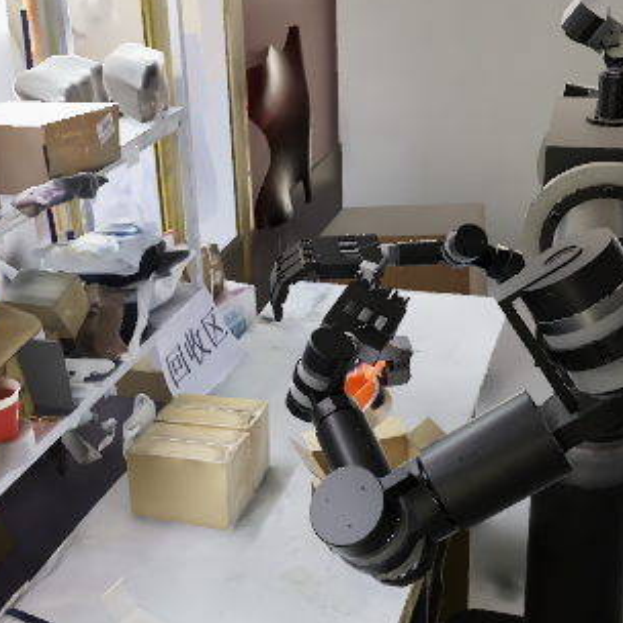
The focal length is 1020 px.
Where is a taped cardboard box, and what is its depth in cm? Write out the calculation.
Position in the image: (203, 470)
Opposite edges: (127, 469), (251, 483)
Apparent span = √((251 − 127)² + (483 − 469)²) = 125 px
True span ≈ 23.4 cm
Distance = focal length × true span ÷ apparent span = 1020 × 23.4 ÷ 125 = 190.9 cm
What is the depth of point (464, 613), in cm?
219.4
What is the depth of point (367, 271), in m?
2.032
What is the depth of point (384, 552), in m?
1.180
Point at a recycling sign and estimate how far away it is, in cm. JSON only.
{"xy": [212, 359], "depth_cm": 239.7}
